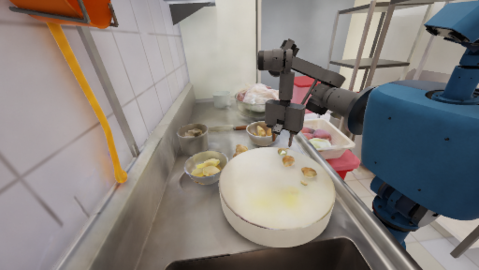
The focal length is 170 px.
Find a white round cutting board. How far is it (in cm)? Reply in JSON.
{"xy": [245, 189], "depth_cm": 54.9}
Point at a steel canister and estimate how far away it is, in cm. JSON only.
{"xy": [193, 148], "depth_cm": 84.6}
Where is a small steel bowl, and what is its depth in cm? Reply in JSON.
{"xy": [207, 155], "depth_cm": 77.2}
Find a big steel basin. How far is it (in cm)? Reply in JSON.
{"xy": [256, 110], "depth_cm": 116.3}
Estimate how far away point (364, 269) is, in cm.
43.6
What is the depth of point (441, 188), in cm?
36.3
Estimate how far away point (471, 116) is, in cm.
30.0
